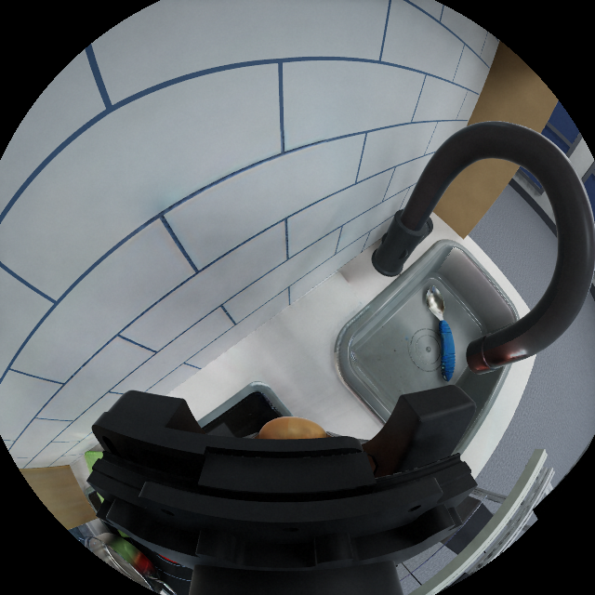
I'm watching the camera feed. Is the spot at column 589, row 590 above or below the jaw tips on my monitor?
Below.

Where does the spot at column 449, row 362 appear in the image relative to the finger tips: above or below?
Above.

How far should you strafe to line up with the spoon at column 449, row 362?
19.7 centimetres to the right.

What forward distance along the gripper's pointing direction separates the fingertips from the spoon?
8.6 centimetres.

